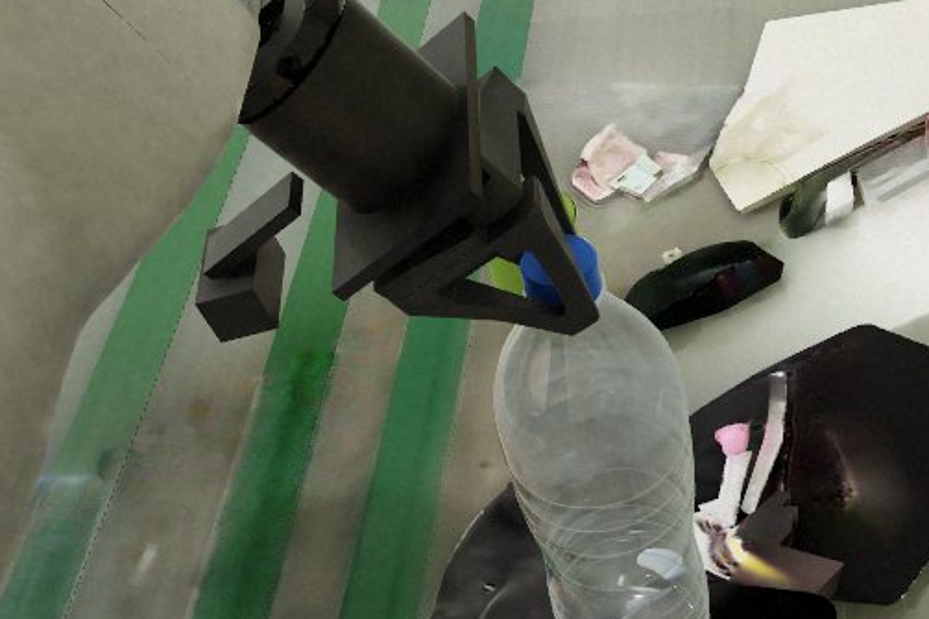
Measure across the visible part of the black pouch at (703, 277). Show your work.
Physical size ≈ 4.8 cm
Opposite edges: (695, 251), (714, 313)
Size in pixels = √((714 - 695)² + (313 - 251)²) = 65 px
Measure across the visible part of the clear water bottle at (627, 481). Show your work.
Physical size ≈ 8.1 cm
Opposite edges: (522, 514), (694, 461)
Size in pixels = √((694 - 522)² + (514 - 461)²) = 180 px
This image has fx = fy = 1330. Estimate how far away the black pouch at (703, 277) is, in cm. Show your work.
Distance = focal length × physical size / size in pixels = 1330 × 4.8 / 65 = 98.2 cm
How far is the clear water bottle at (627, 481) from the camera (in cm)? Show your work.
Distance = focal length × physical size / size in pixels = 1330 × 8.1 / 180 = 59.9 cm
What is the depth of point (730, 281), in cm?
98.1
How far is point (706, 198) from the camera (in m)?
1.077
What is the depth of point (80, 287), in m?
0.281
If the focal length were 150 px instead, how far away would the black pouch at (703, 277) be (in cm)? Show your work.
Distance = focal length × physical size / size in pixels = 150 × 4.8 / 65 = 11.1 cm
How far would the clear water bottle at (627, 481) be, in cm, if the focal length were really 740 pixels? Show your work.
Distance = focal length × physical size / size in pixels = 740 × 8.1 / 180 = 33.3 cm
